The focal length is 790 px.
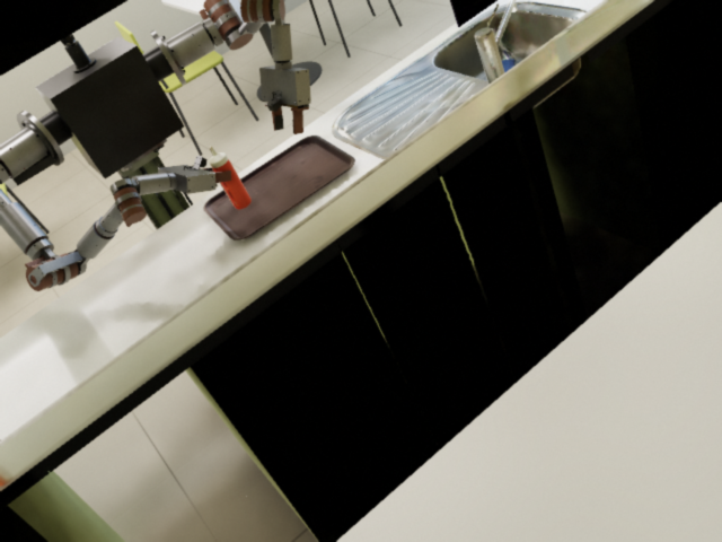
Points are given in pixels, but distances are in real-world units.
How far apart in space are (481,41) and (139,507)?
196.4 cm

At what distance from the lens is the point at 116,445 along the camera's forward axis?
10.202ft

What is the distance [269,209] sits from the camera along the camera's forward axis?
2219 millimetres

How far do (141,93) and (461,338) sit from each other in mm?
1188

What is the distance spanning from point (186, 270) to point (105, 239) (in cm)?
24.5

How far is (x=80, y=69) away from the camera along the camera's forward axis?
2228 mm

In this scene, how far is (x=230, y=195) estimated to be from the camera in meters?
2.140

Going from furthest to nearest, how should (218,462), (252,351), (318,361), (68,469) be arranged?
(68,469)
(218,462)
(318,361)
(252,351)

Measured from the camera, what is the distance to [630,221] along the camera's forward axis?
2849 millimetres

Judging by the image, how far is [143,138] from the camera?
7.659 feet

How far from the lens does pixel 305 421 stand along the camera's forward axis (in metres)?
2.163

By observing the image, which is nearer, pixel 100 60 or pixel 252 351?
pixel 252 351

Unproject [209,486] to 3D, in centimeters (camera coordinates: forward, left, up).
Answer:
(277.3, 53.3, -75.5)

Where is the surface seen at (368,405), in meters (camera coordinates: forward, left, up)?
(2.276, -0.021, -0.389)

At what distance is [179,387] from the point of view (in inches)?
127.25

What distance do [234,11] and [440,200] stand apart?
842 mm

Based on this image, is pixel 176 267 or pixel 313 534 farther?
pixel 313 534
